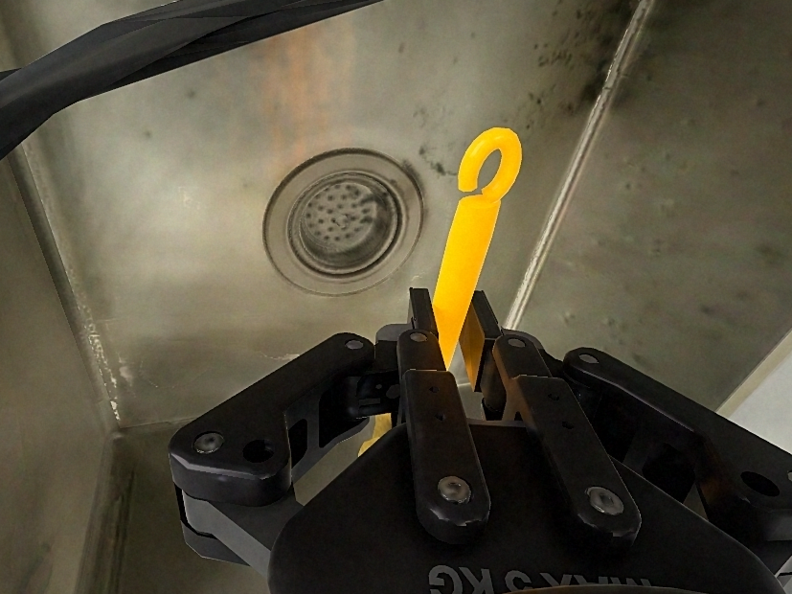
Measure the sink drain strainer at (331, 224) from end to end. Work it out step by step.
True size ~ 7.7 cm
Edges: (290, 224), (397, 224)
Size in the image = 397 - 290 = 107 px
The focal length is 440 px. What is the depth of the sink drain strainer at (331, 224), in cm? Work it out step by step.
Depth = focal length * true size / size in the image = 440 * 7.7 / 107 = 31.7 cm
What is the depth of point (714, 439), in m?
0.095
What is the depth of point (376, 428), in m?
0.253
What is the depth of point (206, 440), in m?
0.085
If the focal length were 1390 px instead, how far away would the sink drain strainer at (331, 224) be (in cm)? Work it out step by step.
Depth = focal length * true size / size in the image = 1390 * 7.7 / 107 = 100.0 cm
